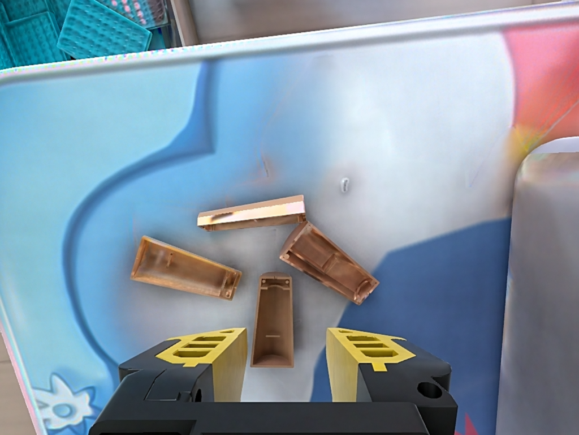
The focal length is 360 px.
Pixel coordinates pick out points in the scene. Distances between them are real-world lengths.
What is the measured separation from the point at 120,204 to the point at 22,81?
0.064m

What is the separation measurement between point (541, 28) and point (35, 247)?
0.820ft

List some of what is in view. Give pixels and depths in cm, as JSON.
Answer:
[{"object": "casing", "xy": [270, 353], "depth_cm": 18.8}]

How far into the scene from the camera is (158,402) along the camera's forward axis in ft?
0.260

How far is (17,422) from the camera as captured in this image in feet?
2.681

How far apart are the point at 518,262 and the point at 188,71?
174 mm

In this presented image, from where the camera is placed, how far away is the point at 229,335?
0.464ft

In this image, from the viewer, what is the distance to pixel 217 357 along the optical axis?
0.108m

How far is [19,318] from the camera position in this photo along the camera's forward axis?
0.179 m

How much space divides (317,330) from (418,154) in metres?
0.101

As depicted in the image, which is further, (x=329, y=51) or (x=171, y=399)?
(x=329, y=51)

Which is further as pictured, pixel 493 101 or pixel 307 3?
pixel 307 3

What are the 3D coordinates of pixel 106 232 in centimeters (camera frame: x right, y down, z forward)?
(-8.7, 0.7, 17.0)

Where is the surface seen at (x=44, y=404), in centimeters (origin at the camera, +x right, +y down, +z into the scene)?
(-13.1, 10.0, 19.2)

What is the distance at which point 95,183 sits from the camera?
0.165 m

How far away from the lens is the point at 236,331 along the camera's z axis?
0.149 meters

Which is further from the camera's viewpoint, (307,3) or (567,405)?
(307,3)

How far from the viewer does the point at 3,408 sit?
2.648ft
